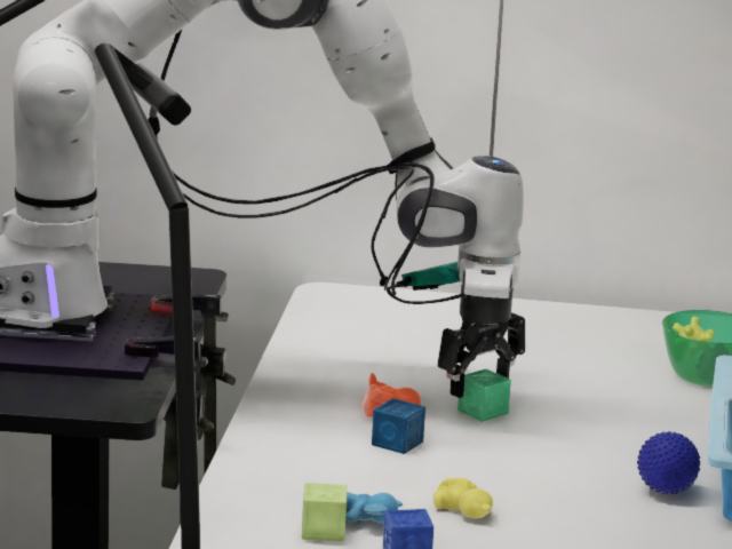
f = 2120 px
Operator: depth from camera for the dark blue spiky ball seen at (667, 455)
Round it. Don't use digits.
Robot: two hundred eighty-one centimetres
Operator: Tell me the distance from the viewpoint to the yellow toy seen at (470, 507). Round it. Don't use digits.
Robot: two hundred seventy-four centimetres
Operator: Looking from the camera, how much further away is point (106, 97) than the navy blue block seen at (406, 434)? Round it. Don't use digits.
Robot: sixty-four centimetres
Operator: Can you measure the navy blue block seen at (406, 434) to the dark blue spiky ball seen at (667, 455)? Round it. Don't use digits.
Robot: thirty-seven centimetres
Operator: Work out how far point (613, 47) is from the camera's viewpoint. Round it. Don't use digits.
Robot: three hundred forty-four centimetres
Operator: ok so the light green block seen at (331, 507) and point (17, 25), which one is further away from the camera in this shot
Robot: point (17, 25)
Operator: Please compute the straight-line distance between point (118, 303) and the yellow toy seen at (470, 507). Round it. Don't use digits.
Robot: sixty-six centimetres
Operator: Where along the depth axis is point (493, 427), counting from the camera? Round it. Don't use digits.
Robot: three hundred five centimetres
